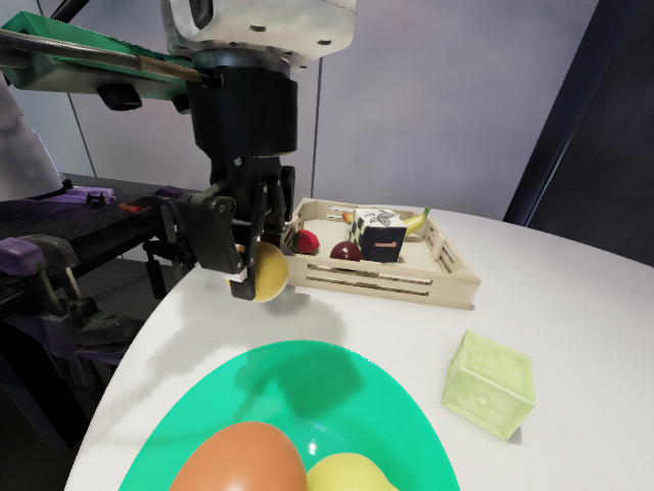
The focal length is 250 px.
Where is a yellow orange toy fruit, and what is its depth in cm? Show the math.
Location: (267, 265)
Endpoints: (270, 299), (271, 244)
Apparent span = √((271 - 270)² + (299 - 244)²) = 55 px
True span ≈ 5.2 cm
Distance = focal length · true span / apparent span = 250 · 5.2 / 55 = 23.6 cm
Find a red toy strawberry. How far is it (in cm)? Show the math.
Location: (299, 244)
Endpoints: (292, 240), (318, 240)
Apparent span = 318 - 292 = 26 px
True span ≈ 4.7 cm
Distance = focal length · true span / apparent span = 250 · 4.7 / 26 = 45.2 cm
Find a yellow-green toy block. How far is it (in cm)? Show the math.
Location: (502, 398)
Endpoints: (449, 365), (534, 407)
Apparent span = √((534 - 449)² + (407 - 365)²) = 95 px
True span ≈ 8.1 cm
Distance = focal length · true span / apparent span = 250 · 8.1 / 95 = 21.3 cm
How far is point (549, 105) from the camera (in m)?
1.023
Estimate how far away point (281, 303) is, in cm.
33.7
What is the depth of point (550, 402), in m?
0.245
